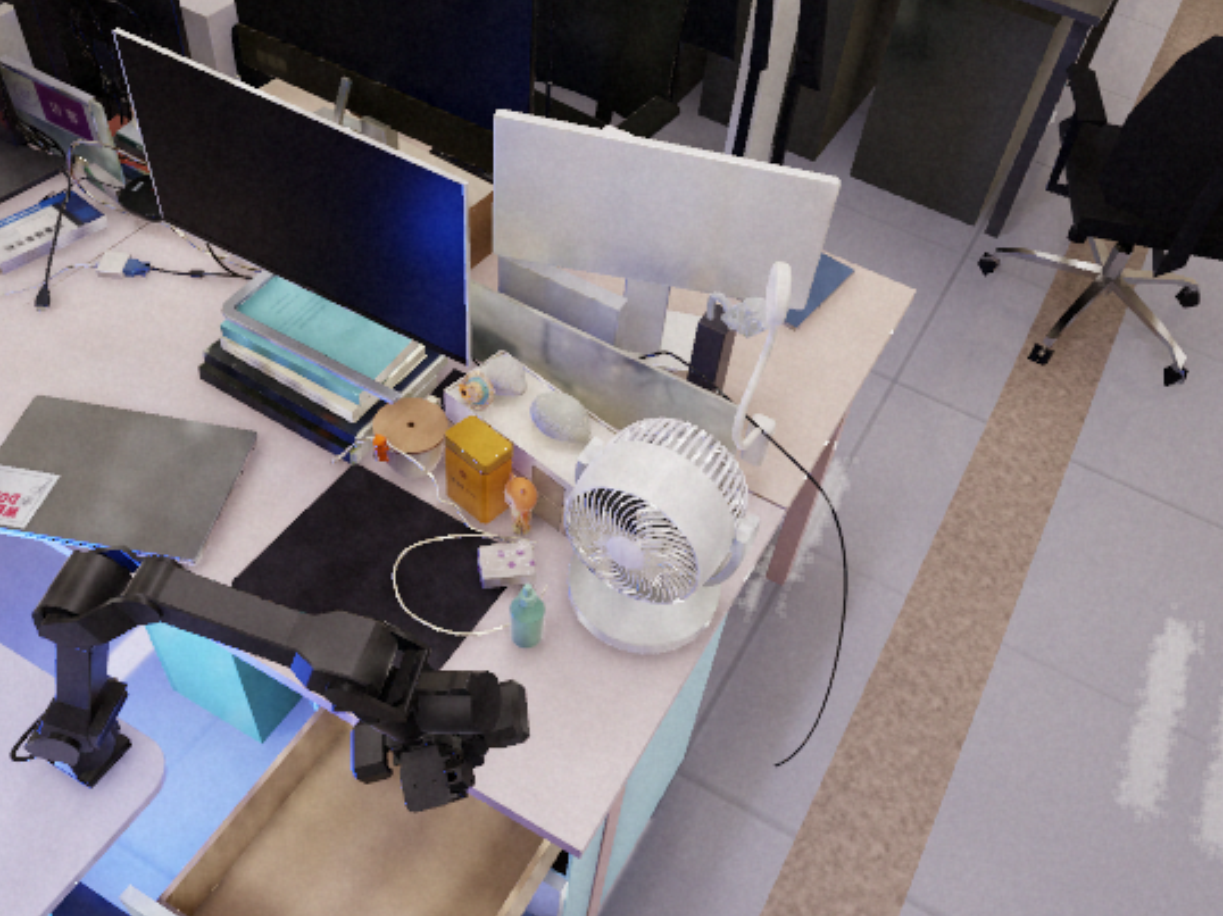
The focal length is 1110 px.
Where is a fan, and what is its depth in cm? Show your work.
Position in the image: (651, 598)
Endpoints: (591, 633), (704, 431)
Size in the image = √((704 - 591)² + (633 - 431)²) = 231 px
Real size ≈ 30.1 cm
Depth = focal length × real size / size in the image = 1110 × 30.1 / 231 = 144.6 cm
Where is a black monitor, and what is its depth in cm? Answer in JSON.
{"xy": [212, 144], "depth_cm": 144.7}
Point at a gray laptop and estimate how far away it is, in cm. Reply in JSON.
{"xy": [32, 489], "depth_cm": 147.5}
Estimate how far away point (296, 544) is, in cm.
149.0
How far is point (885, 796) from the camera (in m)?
2.16
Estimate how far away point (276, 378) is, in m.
1.61
